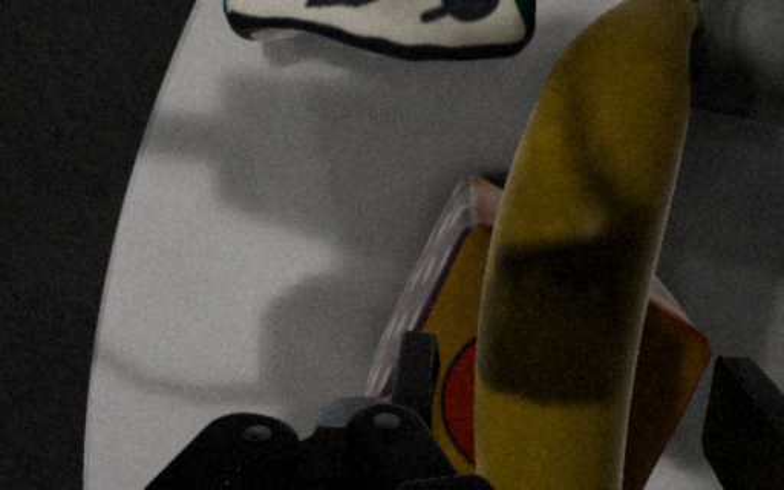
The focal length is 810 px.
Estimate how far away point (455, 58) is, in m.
0.20
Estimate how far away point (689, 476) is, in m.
0.31
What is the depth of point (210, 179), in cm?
28.7
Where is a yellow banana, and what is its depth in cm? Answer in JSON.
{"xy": [588, 190], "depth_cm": 16.8}
